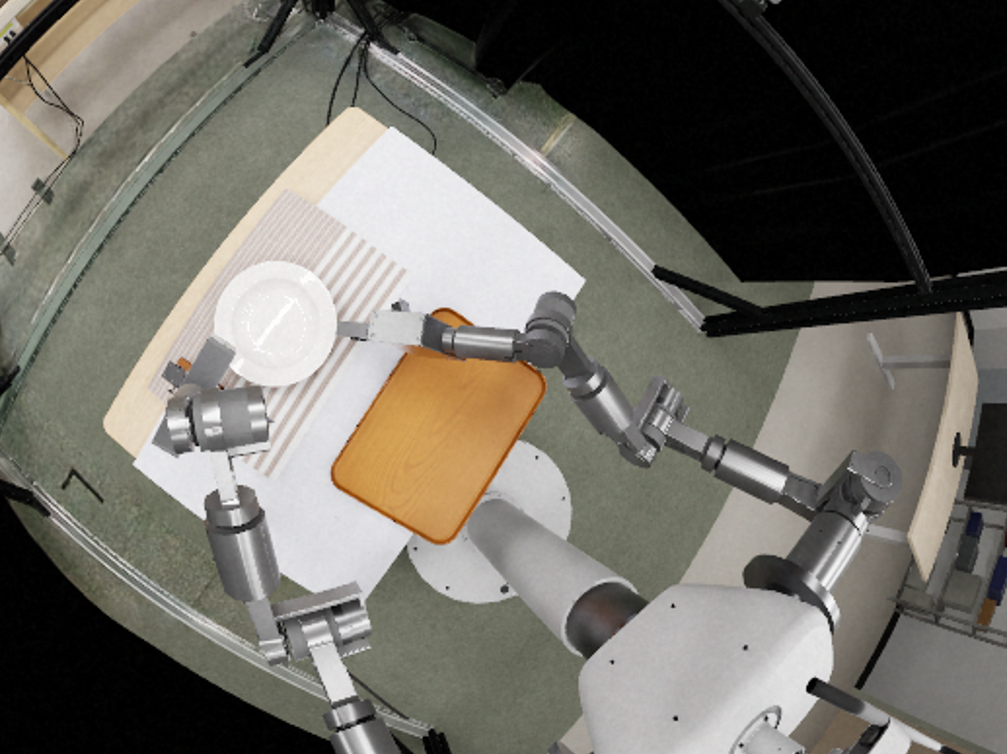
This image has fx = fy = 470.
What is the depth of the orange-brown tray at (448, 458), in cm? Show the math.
Physical size ≈ 26.6 cm
Opposite edges: (378, 391), (500, 469)
Size in pixels = √((500 - 378)² + (469 - 391)²) = 145 px
Distance from the camera = focal length × physical size / size in pixels = 470 × 26.6 / 145 = 86.2 cm
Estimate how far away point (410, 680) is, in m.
1.494
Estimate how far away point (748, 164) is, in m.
1.241
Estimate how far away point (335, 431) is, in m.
0.792
